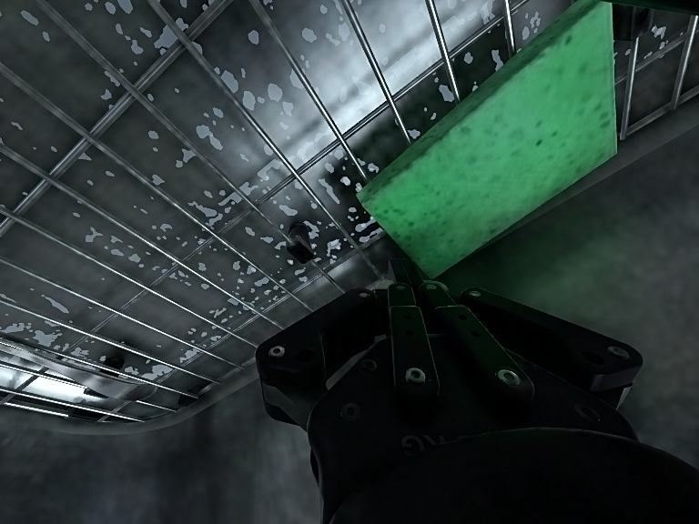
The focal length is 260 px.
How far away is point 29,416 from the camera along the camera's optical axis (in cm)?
19.4

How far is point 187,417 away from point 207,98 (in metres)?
0.25

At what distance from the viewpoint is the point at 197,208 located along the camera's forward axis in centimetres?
15.8

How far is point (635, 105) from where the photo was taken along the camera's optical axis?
15.7 centimetres

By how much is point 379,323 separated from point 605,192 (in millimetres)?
152

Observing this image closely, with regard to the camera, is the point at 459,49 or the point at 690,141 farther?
the point at 690,141

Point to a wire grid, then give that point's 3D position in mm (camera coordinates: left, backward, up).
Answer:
[83,412], at (215, -211, -122)

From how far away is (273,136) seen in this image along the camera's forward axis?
0.467 feet

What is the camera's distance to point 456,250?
0.520ft

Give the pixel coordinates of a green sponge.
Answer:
(530, 136)

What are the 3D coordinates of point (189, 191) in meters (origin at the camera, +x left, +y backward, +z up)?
(0.092, -0.151, 0.041)

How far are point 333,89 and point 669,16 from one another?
183mm

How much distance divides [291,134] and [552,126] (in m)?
0.13

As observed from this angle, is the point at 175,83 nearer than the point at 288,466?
Yes

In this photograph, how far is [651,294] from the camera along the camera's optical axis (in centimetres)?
11.7

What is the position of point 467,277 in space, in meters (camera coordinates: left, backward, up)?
(-0.075, -0.166, -0.010)

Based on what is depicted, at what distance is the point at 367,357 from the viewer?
3.39 inches

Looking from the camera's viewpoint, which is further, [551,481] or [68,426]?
[68,426]

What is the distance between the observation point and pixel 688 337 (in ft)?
0.34
